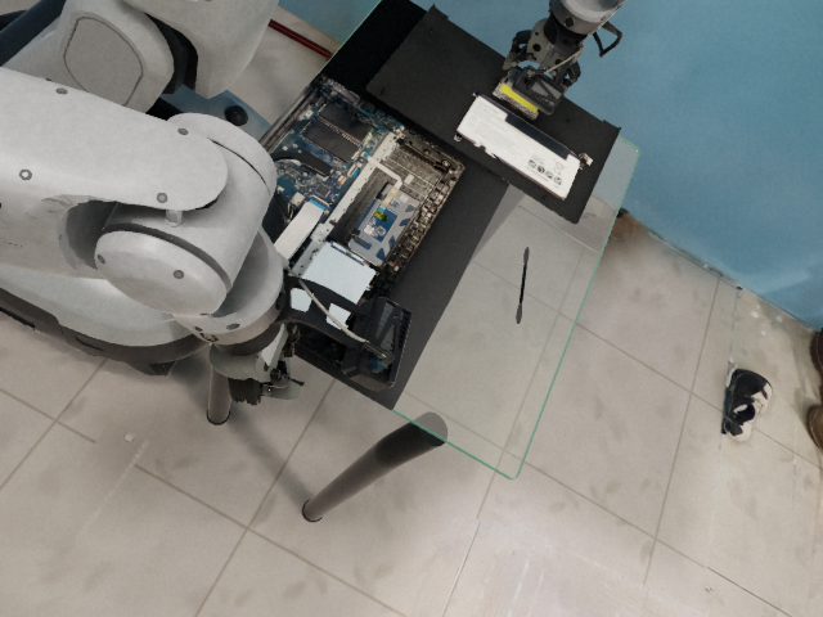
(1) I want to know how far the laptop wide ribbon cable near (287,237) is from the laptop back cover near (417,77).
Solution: The distance is about 36.5 centimetres.
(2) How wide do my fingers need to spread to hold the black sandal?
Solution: Something like 10.3 centimetres.
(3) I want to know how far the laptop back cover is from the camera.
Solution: I'd say 96.7 centimetres.
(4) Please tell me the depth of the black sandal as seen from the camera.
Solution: Roughly 182.2 centimetres.
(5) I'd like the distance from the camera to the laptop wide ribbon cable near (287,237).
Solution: 77.2 centimetres or so.
